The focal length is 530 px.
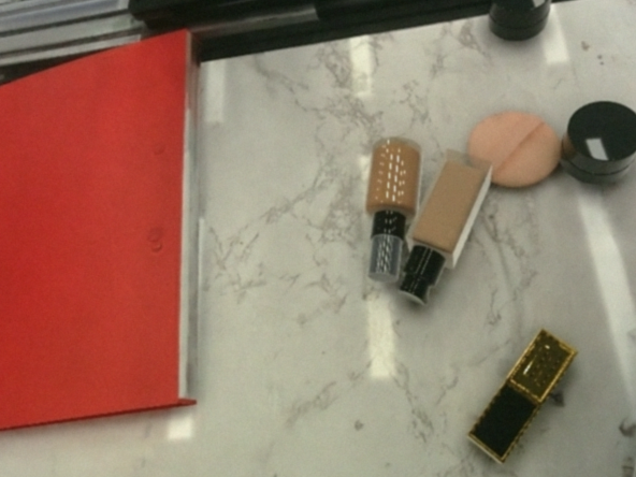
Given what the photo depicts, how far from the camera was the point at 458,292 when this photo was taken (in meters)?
0.347

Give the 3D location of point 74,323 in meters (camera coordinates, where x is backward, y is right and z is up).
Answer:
(-0.387, -0.172, -0.060)

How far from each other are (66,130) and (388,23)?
0.967 feet

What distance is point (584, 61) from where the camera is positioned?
0.388m

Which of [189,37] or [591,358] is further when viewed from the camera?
[189,37]

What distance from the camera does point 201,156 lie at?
1.442ft

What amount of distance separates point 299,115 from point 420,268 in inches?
6.89

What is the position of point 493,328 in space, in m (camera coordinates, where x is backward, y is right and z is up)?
(-0.334, 0.110, -0.056)

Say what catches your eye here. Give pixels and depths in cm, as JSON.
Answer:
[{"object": "peach round powder puff", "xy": [506, 139], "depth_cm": 36.8}, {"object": "red folder", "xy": [27, 237], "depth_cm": 43.1}, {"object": "brown foundation bottle", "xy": [402, 199], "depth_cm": 34.4}]

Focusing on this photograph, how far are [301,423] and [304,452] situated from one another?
0.017 meters

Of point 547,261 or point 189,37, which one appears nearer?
point 547,261

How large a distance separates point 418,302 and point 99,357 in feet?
0.718

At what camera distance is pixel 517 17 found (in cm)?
38.6

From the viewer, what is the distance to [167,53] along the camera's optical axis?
0.465m

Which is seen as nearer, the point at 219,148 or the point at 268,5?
the point at 219,148

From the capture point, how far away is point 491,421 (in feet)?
0.966

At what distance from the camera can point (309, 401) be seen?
34.5cm

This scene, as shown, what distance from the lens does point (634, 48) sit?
0.383 metres
